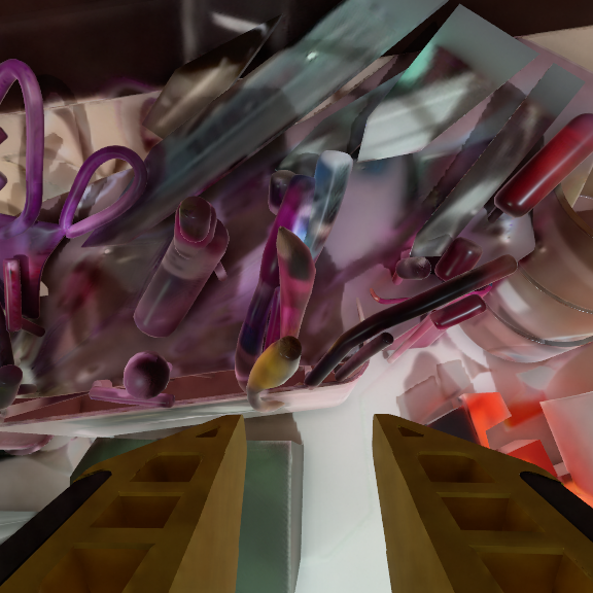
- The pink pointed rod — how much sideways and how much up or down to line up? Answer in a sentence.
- The move is 0.5 cm to the left and 4.5 cm up.
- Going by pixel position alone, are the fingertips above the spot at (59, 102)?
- No.
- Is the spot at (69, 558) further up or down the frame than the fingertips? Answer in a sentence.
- The spot at (69, 558) is further down in the frame.
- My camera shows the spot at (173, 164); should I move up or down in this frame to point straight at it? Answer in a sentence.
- Go up to aim at the spot at (173, 164).
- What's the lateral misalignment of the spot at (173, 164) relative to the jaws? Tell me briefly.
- Maybe 6.5 cm to the left.
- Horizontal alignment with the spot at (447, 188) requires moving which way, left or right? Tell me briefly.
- Right, no doubt.
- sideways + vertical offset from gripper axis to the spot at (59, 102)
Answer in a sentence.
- That's 12.7 cm to the left and 9.0 cm up.
